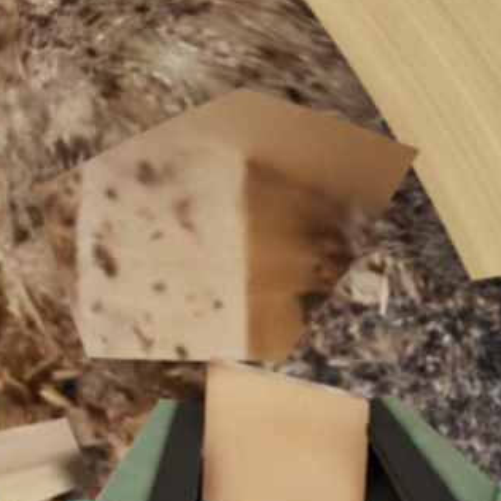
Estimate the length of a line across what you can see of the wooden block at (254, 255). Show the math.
Real size ≈ 16.3 cm
Edges: (189, 109), (294, 346)
Apparent size = √((294 - 189)² + (346 - 109)²) = 259 px
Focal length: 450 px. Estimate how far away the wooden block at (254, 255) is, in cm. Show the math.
Depth = focal length × real size / apparent size = 450 × 16.3 / 259 = 28.3 cm
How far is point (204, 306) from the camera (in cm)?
25.9
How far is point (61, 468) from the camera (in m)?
0.256
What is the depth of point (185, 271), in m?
0.263
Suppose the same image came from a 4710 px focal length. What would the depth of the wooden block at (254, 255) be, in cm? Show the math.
Depth = focal length × real size / apparent size = 4710 × 16.3 / 259 = 296.4 cm
